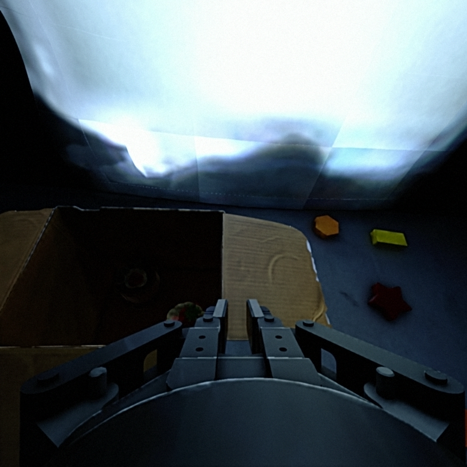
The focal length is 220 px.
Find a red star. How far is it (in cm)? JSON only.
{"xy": [392, 301], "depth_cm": 36.9}
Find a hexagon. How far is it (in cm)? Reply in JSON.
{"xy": [325, 229], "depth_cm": 44.1}
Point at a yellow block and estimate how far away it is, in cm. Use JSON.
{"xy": [383, 240], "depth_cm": 43.6}
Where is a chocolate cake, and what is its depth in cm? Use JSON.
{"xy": [137, 292], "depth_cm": 31.3}
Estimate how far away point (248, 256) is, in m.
0.229
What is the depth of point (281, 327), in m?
0.104
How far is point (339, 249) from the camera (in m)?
0.436
